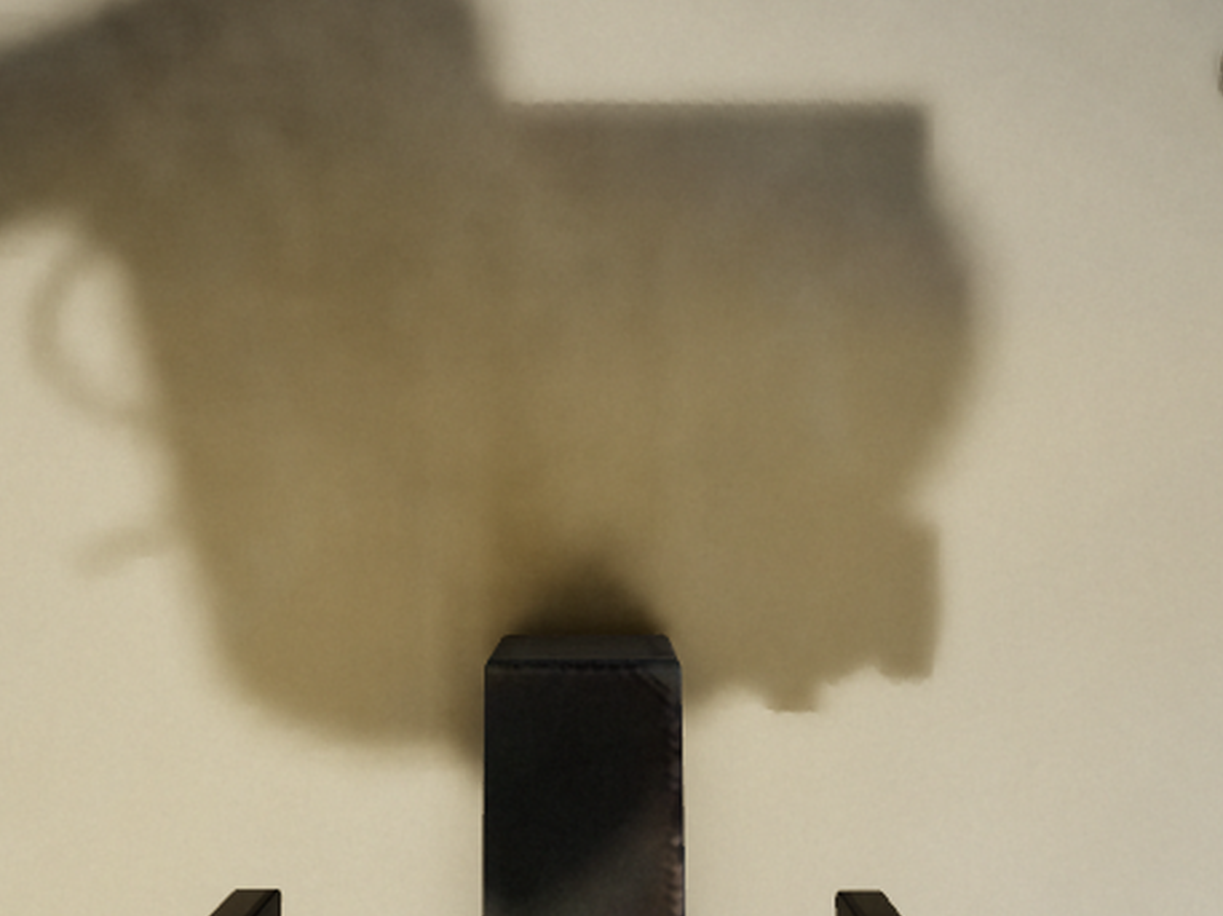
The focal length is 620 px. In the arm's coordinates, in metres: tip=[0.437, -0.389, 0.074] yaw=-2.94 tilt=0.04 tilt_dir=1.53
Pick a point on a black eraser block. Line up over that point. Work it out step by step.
Black eraser block: at (611, 737)
Spot straight below the gripper: (575, 784)
Offset right in the image ≈ 0.008 m
Offset up in the image ≈ 0.012 m
Image right, in the arm's axes = (cos(yaw), sin(yaw)) = (cos(-2.94), sin(-2.94)) = (-0.980, -0.200)
Image up, in the arm's axes = (-sin(yaw), cos(yaw)) = (0.200, -0.980)
Move = offset right · image right + offset up · image up = 0.008 · (-0.980, -0.200) + 0.012 · (0.200, -0.980) = (-0.005, -0.013) m
New position = tip + move = (0.437, -0.389) + (-0.005, -0.013) = (0.432, -0.402) m
Length of the move = √((-0.005)² + (-0.013)²) = 0.014 m
Already lined up (within 0.02 m)? 0.014 < 0.02, so yes
